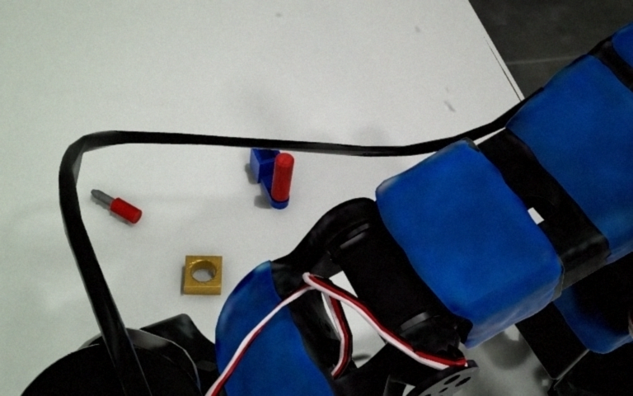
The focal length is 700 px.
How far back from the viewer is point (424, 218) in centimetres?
20.6

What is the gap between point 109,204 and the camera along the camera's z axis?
0.444m

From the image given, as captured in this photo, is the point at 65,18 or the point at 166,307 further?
the point at 65,18

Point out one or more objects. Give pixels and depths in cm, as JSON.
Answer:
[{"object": "block", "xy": [212, 288], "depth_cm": 41.4}, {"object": "crank", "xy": [274, 176], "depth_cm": 44.4}, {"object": "bolt", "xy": [125, 214], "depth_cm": 43.8}]

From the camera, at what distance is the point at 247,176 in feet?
1.574

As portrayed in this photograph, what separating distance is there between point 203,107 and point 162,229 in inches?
4.36

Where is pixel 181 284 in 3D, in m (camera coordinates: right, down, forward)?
(-0.081, 0.052, 0.424)

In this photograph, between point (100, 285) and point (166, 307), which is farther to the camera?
point (166, 307)

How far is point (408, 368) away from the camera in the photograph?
0.195 meters

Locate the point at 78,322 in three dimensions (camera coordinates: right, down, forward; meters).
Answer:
(-0.136, 0.071, 0.401)

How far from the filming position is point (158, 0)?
1.899 feet

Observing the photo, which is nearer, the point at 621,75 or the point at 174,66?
the point at 621,75

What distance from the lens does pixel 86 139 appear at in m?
0.161

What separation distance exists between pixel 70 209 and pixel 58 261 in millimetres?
324

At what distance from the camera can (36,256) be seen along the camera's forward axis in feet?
1.386

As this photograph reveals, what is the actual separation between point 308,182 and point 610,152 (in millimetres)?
290

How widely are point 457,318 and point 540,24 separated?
1801 mm

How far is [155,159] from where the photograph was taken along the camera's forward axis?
1.570 feet
